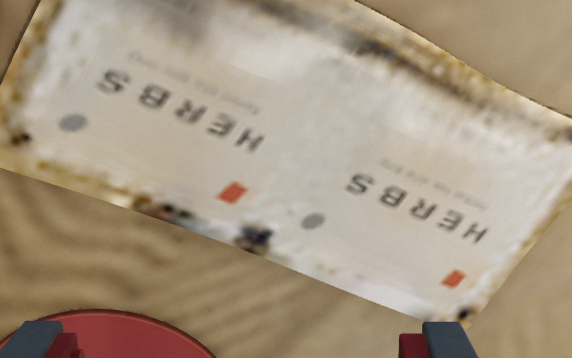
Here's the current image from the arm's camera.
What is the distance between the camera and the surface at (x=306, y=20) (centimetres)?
25.1cm.
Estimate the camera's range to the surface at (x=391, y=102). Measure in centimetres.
26.2cm.
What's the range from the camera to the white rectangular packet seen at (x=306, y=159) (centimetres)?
26.9cm.
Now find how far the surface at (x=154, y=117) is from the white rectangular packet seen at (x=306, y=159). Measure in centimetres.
4.4cm.
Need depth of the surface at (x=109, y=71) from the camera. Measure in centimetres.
25.3cm.
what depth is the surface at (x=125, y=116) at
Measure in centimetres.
25.9cm.
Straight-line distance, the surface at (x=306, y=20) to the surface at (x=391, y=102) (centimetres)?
3.3cm.
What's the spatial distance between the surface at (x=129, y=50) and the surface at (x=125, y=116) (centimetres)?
1.8cm.
